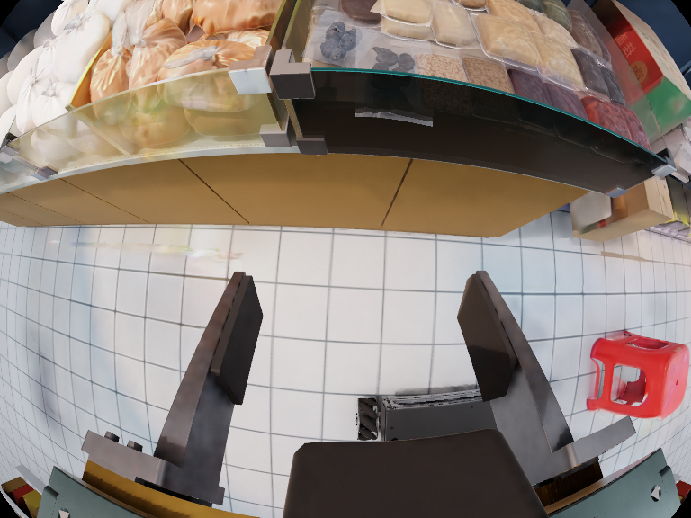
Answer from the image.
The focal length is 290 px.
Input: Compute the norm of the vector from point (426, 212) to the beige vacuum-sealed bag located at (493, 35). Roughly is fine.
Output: Roughly 0.54 meters
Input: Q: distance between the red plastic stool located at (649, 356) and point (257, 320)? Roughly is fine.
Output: Roughly 1.51 meters
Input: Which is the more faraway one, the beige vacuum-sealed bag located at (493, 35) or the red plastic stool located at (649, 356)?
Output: The red plastic stool
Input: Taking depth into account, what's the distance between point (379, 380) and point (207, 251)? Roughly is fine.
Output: Roughly 0.87 meters
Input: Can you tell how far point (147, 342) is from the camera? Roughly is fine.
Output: Roughly 1.04 meters
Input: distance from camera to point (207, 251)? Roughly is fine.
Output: Roughly 1.10 meters
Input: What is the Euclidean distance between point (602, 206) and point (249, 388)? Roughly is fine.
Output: Roughly 1.56 meters
